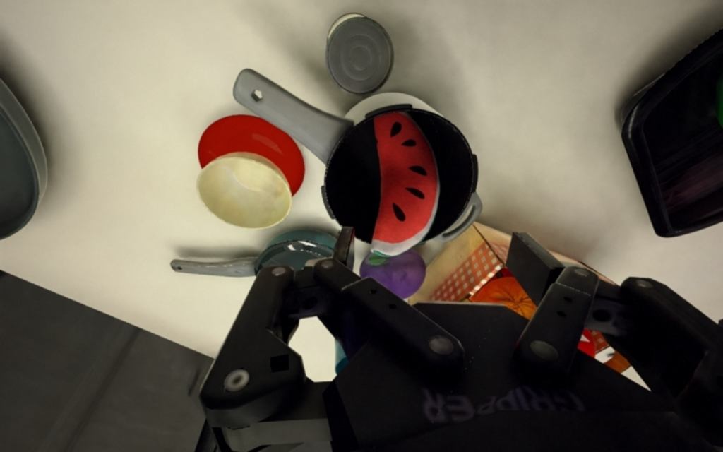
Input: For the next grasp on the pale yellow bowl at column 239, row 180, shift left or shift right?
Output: In this image, the pale yellow bowl at column 239, row 180 sits on the gripper's left.
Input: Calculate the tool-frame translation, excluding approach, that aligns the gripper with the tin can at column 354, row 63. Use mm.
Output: The sideways and vertical offset from the gripper's axis to the tin can at column 354, row 63 is 47 mm to the left and 95 mm up.
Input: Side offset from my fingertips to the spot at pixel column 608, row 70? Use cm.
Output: Seen from the wrist camera, the spot at pixel column 608, row 70 is offset from the fingertips by 17.5 cm to the right.
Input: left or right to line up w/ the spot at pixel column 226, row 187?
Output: To line up with the spot at pixel column 226, row 187, the gripper must shift left.
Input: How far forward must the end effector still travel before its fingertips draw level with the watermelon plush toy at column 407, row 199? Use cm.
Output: The forward offset of the watermelon plush toy at column 407, row 199 from the gripper's fingertips along the gripper's axis is 5.1 cm.
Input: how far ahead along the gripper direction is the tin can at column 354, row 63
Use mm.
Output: Only counting the approach direction, the tin can at column 354, row 63 is forward of the fingertip plane by 52 mm.
